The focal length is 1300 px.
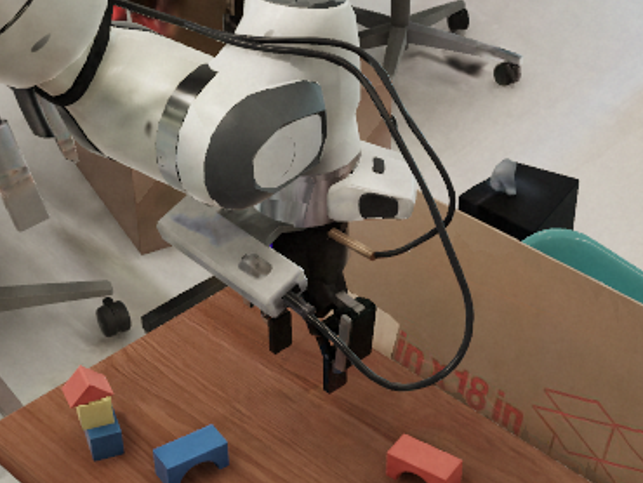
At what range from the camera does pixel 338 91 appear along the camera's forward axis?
92.2cm

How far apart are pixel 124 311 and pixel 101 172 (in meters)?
0.448

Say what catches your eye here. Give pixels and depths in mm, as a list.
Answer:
- red arch (438, 478): 1100 mm
- blue block (106, 447): 1155 mm
- blue arch (193, 449): 1130 mm
- red triangle roof block (82, 383): 1134 mm

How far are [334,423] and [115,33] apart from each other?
456 millimetres

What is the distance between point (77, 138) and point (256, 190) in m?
0.153

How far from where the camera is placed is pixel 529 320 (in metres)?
1.168

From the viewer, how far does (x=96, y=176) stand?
283.4 centimetres

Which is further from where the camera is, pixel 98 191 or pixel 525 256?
pixel 98 191

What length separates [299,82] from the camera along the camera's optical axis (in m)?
0.887

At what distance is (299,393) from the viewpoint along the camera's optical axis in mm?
1231

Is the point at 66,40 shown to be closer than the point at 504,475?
Yes

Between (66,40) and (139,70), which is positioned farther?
(139,70)

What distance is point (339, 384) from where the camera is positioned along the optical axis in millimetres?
1091

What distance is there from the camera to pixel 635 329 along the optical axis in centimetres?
109.0

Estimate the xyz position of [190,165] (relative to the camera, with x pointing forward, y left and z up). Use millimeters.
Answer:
(863, 87, 50)

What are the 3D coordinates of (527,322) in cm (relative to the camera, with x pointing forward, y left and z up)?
(117.0, -18.6, -7.3)

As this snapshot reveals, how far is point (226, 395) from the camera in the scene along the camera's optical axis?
1231mm

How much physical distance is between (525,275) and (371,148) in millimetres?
229
